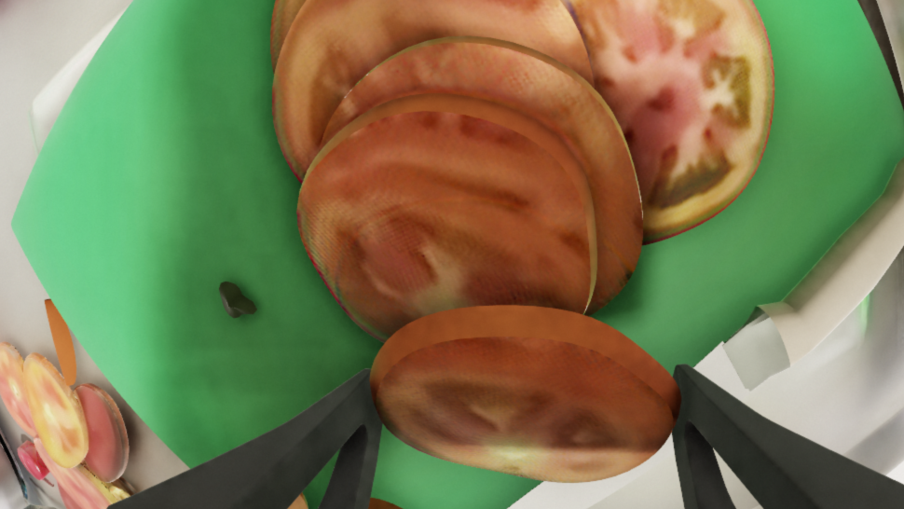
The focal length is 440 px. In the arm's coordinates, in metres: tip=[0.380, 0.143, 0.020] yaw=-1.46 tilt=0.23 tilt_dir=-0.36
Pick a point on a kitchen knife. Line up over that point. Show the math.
Kitchen knife: at (769, 337)
Going straight down, the gripper lands at: (517, 347)
Offset right in the picture ≈ 0.078 m
Offset up in the picture ≈ 0.001 m
Picture right, in the arm's axes = (cos(yaw), sin(yaw)) = (cos(-1.46), sin(-1.46)) = (0.111, -0.994)
Picture up, in the arm's axes = (-sin(yaw), cos(yaw)) = (0.994, 0.111)
Move = offset right × picture right + offset up × picture up = 0.078 × (0.111, -0.994) + 0.001 × (0.994, 0.111) = (0.010, -0.077) m
Target = tip + move = (0.380, 0.143) + (0.010, -0.077) = (0.390, 0.066) m
Distance to move = √(0.010² + (-0.077)²) = 0.078 m
Lined up already (within 0.02 m)? 0.078 ≥ 0.02, so no
